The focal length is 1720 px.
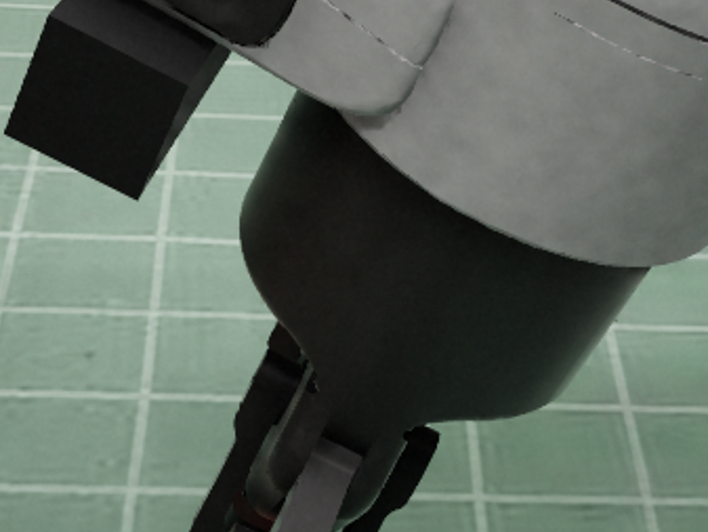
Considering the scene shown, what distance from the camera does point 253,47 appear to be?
0.285 metres

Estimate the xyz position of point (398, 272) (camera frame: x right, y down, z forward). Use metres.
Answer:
(0.008, 0.001, 0.298)

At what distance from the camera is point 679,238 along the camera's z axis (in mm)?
291

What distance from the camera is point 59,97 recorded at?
0.932ft

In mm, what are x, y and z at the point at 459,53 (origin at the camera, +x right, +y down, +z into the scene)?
(16, -33, 269)

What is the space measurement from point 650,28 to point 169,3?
0.263 feet

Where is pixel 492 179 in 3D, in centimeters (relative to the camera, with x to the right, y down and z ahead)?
(2.2, -1.4, 27.6)

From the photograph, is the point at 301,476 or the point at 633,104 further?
the point at 301,476

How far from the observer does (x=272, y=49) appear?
11.16 inches

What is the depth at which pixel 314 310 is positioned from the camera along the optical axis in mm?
310

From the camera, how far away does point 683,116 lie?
268mm

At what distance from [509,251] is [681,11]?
0.182 feet

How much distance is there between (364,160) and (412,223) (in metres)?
0.014

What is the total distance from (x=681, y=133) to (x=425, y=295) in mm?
55

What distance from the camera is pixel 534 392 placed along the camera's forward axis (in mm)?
320

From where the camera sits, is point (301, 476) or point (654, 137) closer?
point (654, 137)

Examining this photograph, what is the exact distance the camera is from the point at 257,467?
34.2cm

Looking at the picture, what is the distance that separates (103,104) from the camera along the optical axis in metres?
0.283

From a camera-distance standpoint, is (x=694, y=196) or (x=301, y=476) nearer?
(x=694, y=196)

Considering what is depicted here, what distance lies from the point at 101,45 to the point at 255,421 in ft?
0.316

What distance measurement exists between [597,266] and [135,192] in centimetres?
8.1
